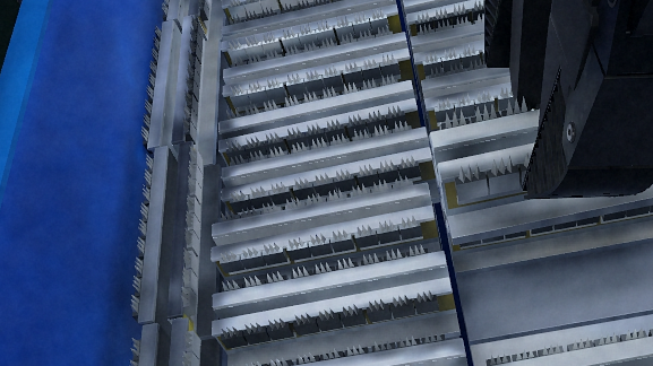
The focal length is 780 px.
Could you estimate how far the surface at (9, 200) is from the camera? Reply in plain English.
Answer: It's roughly 30.5 centimetres from the lens.
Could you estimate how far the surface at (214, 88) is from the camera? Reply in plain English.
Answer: It's roughly 49.8 centimetres from the lens.
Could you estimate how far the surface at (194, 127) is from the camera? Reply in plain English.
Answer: It's roughly 45.4 centimetres from the lens.
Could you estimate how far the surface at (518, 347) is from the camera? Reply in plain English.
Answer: It's roughly 35.2 centimetres from the lens.
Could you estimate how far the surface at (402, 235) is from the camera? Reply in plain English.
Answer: It's roughly 37.7 centimetres from the lens.
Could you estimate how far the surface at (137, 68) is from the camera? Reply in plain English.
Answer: It's roughly 46.9 centimetres from the lens.
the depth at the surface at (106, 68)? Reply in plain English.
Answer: 42.4 centimetres, roughly.
